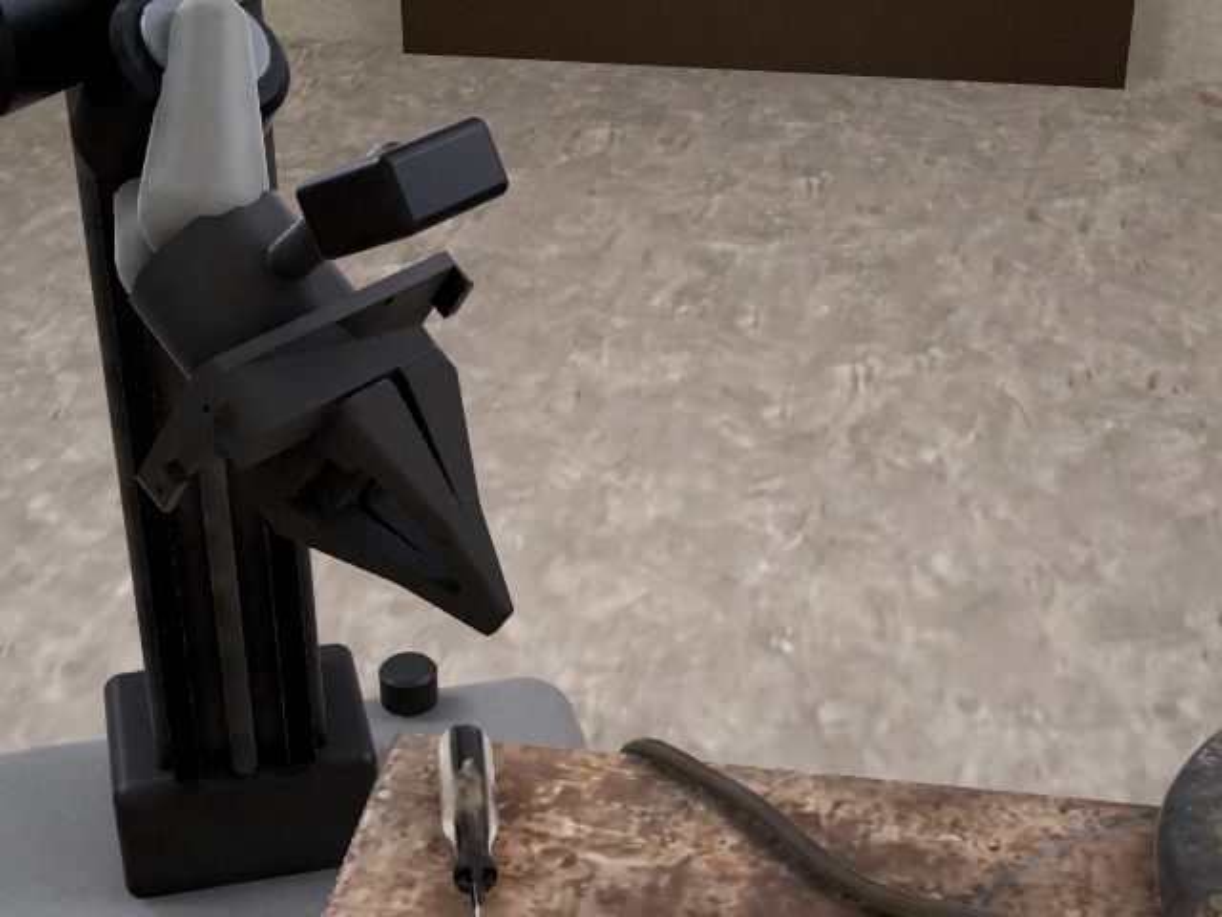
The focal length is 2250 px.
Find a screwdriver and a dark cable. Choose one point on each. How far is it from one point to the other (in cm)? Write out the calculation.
Screwdriver: pixel (474, 820), depth ≈ 70.9 cm
Dark cable: pixel (737, 789), depth ≈ 73.3 cm
Gap in the image plane ≈ 8.4 cm
Depth gap = 73.3 - 70.9 = 2.4 cm
Distance = sqrt(gap in the image plane^2 + depth gap^2) = sqrt(8.4^2 + 2.4^2) = 8.7 cm
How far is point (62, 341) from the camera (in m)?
2.443
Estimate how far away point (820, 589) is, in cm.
202.5
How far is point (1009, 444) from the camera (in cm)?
224.3
